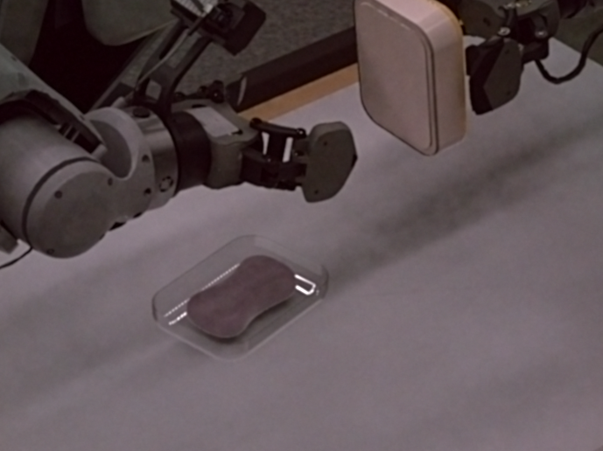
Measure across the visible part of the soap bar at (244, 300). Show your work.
Physical size ≈ 3.9 cm
Edge pixels: (228, 277), (255, 316)
Apparent size = √((255 − 228)² + (316 − 277)²) = 47 px
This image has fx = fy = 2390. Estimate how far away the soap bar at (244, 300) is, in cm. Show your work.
Distance from the camera = focal length × physical size ÷ apparent size = 2390 × 3.9 ÷ 47 = 198.3 cm
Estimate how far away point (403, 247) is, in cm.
197.3
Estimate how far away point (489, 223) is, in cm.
200.1
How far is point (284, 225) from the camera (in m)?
1.997
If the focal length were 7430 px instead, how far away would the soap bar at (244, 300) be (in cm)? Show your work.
Distance from the camera = focal length × physical size ÷ apparent size = 7430 × 3.9 ÷ 47 = 616.5 cm
